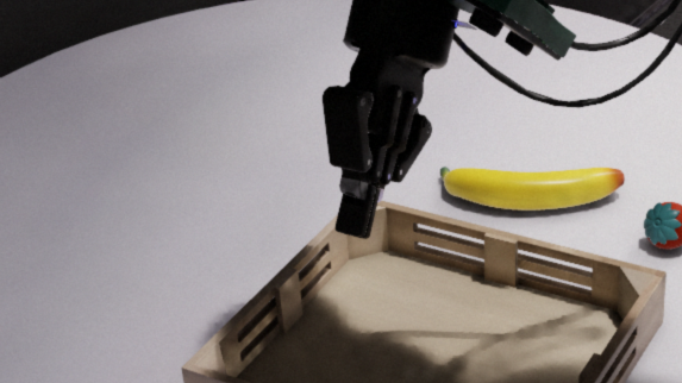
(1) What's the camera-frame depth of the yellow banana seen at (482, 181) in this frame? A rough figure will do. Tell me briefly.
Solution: 1.4 m or so.
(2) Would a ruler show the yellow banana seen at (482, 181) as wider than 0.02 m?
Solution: Yes.
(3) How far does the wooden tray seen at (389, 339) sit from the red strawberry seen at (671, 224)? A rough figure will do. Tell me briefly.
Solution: Straight line: 0.3 m.
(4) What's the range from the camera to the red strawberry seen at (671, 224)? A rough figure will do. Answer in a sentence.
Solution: The camera is 1.3 m from the red strawberry seen at (671, 224).
